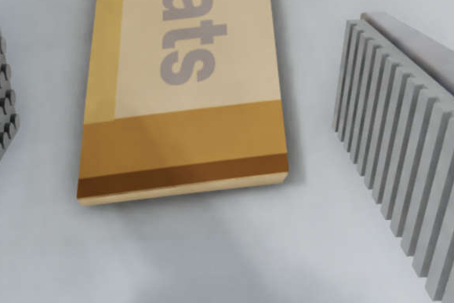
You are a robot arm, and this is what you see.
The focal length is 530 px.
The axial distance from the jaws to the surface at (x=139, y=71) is 0.9 in.
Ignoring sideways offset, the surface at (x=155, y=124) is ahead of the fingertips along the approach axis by 0.4 in.
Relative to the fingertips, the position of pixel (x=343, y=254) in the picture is lower.
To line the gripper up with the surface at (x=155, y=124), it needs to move 0.2 in to the left.
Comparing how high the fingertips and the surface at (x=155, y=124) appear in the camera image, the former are higher.
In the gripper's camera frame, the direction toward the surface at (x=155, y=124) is down.
